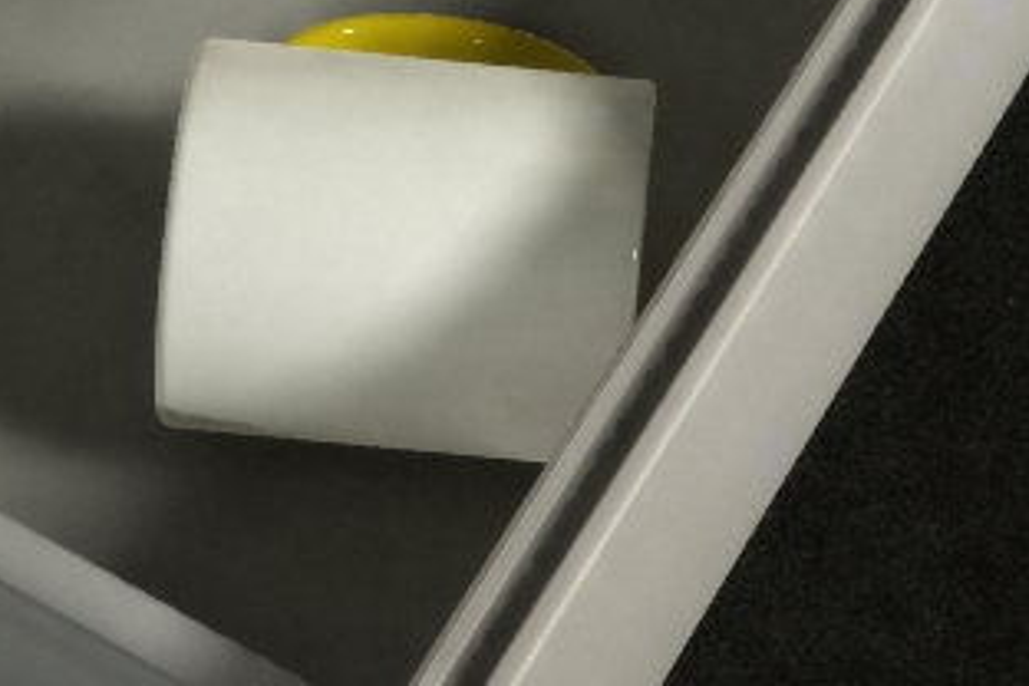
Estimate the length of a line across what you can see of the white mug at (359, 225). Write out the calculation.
Physical size ≈ 9.5 cm
Edge pixels: (165, 207), (639, 253)
Size in pixels = sqrt((639 - 165)^2 + (253 - 207)^2) = 476 px
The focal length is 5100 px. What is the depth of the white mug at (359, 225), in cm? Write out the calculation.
Distance from the camera = focal length * physical size / size in pixels = 5100 * 9.5 / 476 = 101.8 cm
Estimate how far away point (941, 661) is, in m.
1.82
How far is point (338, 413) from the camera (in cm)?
103.6
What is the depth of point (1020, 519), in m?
1.85
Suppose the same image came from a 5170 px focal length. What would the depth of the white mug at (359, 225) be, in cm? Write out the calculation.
Distance from the camera = focal length * physical size / size in pixels = 5170 * 9.5 / 476 = 103.2 cm
